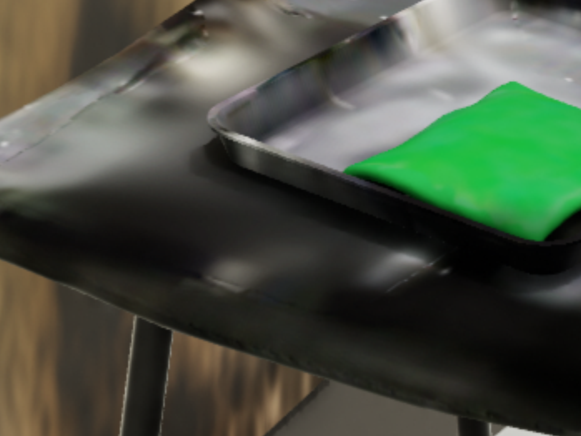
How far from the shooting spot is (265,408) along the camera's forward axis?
2.405m

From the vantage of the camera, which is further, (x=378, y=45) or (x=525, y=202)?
(x=378, y=45)

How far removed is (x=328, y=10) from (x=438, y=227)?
246mm

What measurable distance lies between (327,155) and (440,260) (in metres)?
0.103

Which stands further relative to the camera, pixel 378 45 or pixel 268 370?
pixel 268 370

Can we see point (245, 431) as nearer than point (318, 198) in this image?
No

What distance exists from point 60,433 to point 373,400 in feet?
1.096

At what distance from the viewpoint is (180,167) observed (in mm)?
1717

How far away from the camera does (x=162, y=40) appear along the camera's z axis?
5.958 ft

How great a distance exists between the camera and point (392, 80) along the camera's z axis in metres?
1.787

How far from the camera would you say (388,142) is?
68.18 inches

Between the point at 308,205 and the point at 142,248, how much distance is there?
7.7cm

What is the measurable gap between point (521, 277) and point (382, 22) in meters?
0.211

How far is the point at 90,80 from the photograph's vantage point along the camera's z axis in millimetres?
1783

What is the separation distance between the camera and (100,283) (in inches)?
64.75

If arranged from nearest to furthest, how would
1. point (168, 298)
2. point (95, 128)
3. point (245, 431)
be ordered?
1. point (168, 298)
2. point (95, 128)
3. point (245, 431)

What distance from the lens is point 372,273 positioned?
5.347 ft

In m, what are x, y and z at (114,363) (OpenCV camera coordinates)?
(-0.097, 0.080, 2.220)

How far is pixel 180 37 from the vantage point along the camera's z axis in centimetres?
182.1

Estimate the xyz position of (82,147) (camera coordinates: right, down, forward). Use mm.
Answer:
(-89, -30, 1734)

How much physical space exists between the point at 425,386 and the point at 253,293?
91mm

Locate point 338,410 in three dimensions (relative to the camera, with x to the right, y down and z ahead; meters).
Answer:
(0.029, 0.117, 2.456)

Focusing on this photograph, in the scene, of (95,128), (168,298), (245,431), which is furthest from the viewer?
(245,431)
